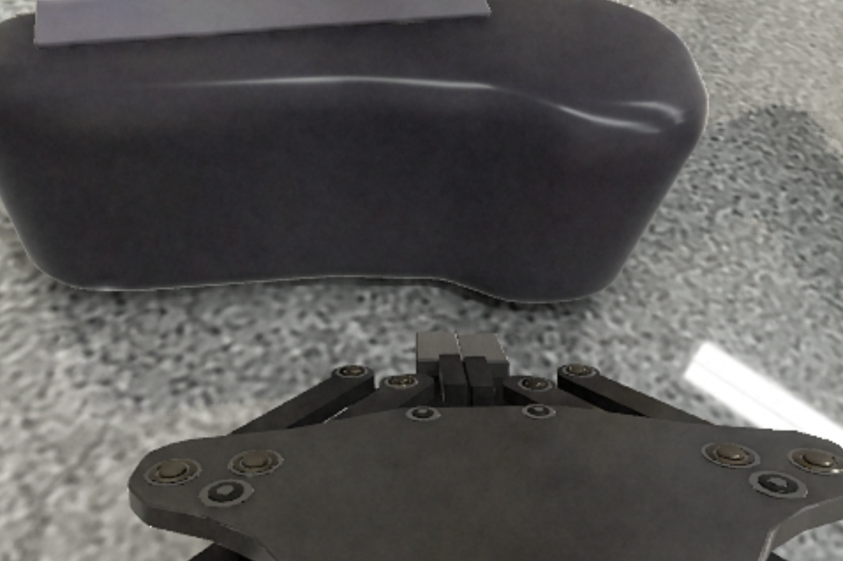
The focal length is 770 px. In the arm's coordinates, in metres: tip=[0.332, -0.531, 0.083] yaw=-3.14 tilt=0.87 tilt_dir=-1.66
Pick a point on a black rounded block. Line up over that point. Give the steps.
Black rounded block: at (268, 127)
Where the gripper would land: (425, 432)
Error right in the image ≈ -0.043 m
Error up in the image ≈ 0.040 m
Image right, in the arm's axes = (cos(yaw), sin(yaw)) = (cos(-3.14), sin(-3.14)) = (-1.000, -0.002)
Image up, in the arm's axes = (-sin(yaw), cos(yaw)) = (0.002, -1.000)
Move = error right * image right + error up * image up = -0.043 * (-1.000, -0.002) + 0.040 * (0.002, -1.000) = (0.043, -0.040) m
Target = tip + move = (0.332, -0.531) + (0.043, -0.040) = (0.375, -0.571) m
Distance to move = sqrt(0.043^2 + (-0.040)^2) = 0.059 m
Lined up before moving (within 0.02 m)? 0.059 >= 0.02, so no
